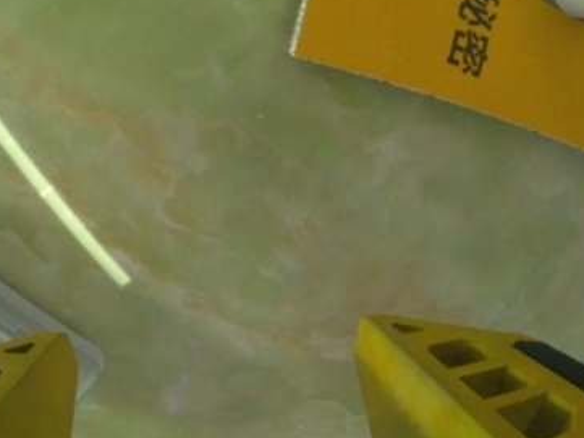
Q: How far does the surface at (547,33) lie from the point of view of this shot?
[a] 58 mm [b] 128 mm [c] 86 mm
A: b
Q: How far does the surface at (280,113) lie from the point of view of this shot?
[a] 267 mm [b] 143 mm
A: b
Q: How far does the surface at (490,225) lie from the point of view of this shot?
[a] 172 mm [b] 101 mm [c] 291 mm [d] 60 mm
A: a
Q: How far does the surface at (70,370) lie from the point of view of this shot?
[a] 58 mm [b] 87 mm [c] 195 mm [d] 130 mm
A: b
